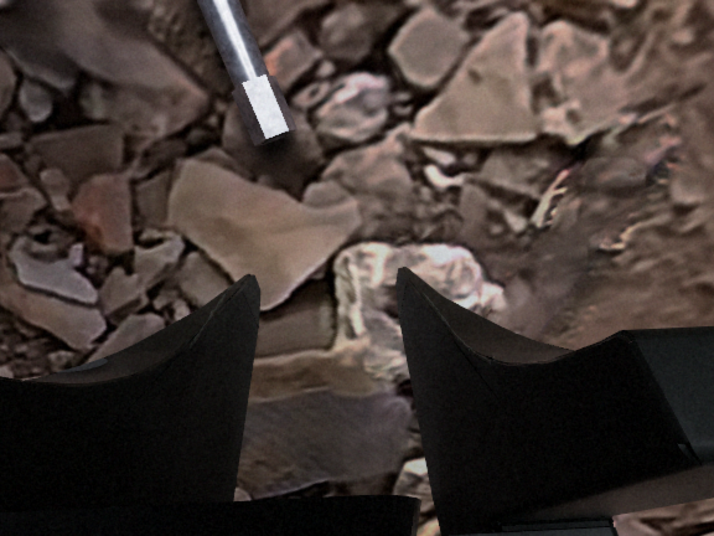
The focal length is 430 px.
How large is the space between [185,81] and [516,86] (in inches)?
5.56

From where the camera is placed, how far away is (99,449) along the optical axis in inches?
2.26

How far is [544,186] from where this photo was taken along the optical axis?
0.20 meters

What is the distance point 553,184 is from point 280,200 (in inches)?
4.92

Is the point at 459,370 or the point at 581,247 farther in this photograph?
the point at 581,247

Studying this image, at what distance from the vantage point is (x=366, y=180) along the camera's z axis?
0.630ft

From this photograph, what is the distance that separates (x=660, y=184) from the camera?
0.649 ft

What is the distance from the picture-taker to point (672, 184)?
0.20 metres

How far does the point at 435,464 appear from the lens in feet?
0.36

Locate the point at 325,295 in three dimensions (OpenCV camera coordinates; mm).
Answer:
(-15, 13, 199)

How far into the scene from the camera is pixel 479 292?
8.08 inches

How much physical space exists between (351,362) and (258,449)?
0.204 feet

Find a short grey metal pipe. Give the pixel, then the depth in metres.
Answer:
[264,93], 0.164 metres

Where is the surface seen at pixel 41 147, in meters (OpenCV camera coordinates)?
(-0.128, -0.049, 0.171)

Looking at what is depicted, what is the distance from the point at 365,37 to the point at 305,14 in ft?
0.09

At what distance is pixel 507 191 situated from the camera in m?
0.20

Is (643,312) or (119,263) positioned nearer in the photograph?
(119,263)

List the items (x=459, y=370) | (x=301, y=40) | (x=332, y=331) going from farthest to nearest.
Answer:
1. (x=332, y=331)
2. (x=301, y=40)
3. (x=459, y=370)
